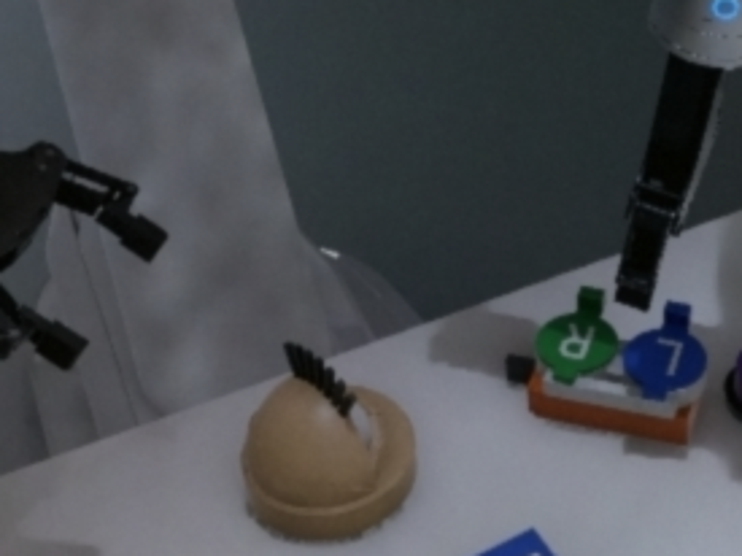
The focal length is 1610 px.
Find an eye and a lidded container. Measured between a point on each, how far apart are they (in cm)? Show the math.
Eye: pixel (357, 446), depth ~ 78.4 cm
Lidded container: pixel (675, 376), depth ~ 83.2 cm
Difference across the image ~ 16.0 cm
Depth difference = 83.2 - 78.4 = 4.8 cm
Total distance = sqrt(difference across the image**2 + depth difference**2) = sqrt(16.0**2 + 4.8**2) = 16.7 cm
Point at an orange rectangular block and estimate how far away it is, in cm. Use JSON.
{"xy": [635, 425], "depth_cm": 84.2}
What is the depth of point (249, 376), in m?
1.455
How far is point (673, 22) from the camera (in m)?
0.716
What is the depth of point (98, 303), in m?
1.611
